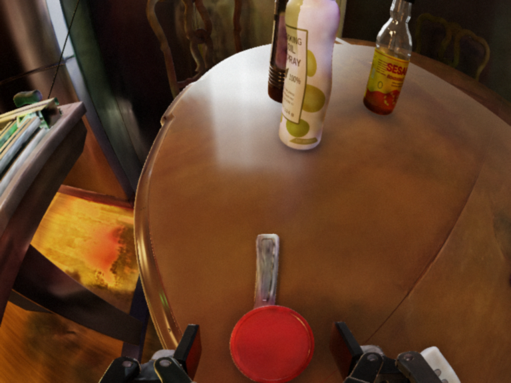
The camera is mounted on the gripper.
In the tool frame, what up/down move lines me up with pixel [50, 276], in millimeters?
Down: 72 mm.

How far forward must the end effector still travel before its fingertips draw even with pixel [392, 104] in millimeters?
190 mm.

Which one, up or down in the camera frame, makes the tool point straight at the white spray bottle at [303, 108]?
Up.

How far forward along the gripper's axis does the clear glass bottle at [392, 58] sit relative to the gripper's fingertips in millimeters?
138 mm.

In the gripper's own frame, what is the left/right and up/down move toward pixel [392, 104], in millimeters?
Right: 206 mm, up: 220 mm.

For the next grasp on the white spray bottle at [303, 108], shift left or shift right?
Right.

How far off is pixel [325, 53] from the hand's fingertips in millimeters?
232 mm.

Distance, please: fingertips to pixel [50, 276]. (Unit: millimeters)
429 mm.

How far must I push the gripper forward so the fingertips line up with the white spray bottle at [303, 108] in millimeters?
101 mm.

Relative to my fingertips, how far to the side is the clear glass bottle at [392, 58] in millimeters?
Right: 185 mm.

